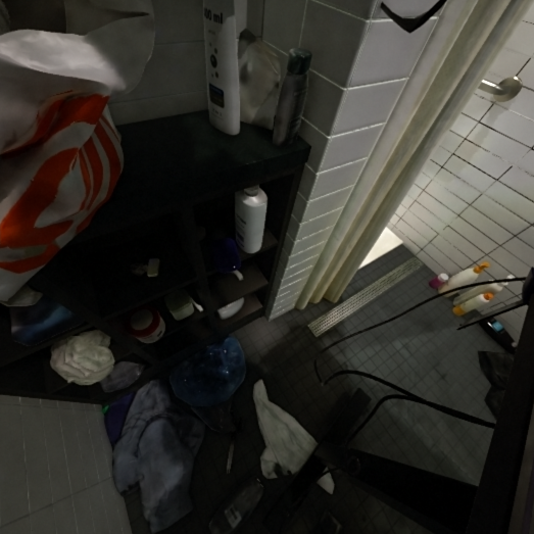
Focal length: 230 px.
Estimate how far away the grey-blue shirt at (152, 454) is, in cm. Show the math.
Real size ≈ 28.9 cm
Edges: (114, 449), (193, 461)
Size in the image = √((193 - 114)² + (461 - 449)²) = 80 px
Distance = focal length × real size / size in the image = 230 × 28.9 / 80 = 83.1 cm
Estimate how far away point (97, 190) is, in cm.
28.5
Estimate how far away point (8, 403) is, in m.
0.558
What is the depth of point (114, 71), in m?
0.201
